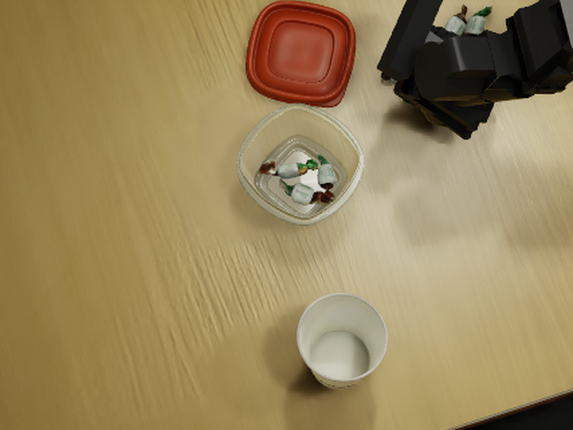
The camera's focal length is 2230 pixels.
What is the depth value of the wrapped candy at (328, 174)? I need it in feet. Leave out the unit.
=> 7.6
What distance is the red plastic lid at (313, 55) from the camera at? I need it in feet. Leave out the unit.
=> 7.8
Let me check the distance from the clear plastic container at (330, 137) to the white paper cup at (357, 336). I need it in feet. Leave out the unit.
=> 0.7
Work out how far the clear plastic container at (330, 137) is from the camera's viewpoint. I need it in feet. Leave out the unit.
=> 7.6
